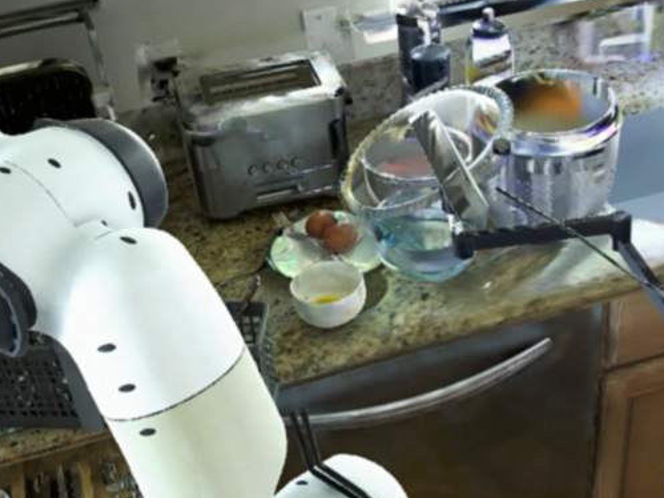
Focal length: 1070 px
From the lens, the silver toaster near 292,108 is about 1.66 meters away.
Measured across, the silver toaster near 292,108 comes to 0.26 meters.
